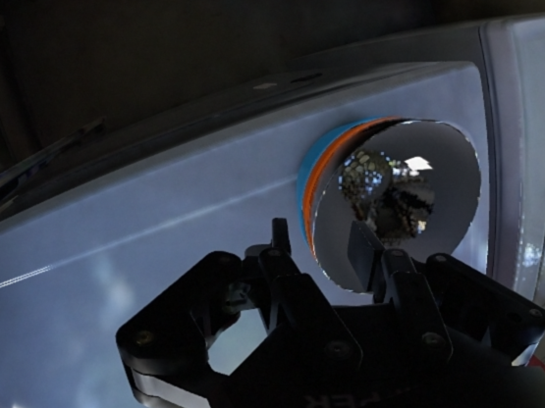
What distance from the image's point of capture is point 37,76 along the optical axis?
888 millimetres

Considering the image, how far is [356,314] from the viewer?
0.093 meters

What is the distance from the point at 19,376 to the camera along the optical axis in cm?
26.3

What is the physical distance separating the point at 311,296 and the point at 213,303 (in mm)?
46

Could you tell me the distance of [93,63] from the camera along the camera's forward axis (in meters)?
0.929

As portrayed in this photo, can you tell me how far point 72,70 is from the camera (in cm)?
91.6

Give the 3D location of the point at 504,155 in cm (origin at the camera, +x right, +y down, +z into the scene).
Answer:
(29.1, -5.5, 33.4)

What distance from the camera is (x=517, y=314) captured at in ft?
0.270

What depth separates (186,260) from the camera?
25.5 cm

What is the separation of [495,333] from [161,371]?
99mm

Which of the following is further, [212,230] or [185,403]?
[212,230]

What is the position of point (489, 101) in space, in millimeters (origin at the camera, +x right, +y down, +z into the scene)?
(265, -119, 322)

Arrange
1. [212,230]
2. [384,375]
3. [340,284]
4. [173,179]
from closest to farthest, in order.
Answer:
1. [384,375]
2. [340,284]
3. [173,179]
4. [212,230]

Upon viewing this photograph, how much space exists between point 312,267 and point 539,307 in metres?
0.209

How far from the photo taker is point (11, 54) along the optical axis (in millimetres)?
826

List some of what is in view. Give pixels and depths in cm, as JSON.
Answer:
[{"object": "blue bowl", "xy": [311, 157], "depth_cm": 21.1}]

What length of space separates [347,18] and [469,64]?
100.2 cm

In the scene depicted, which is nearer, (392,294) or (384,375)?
(384,375)
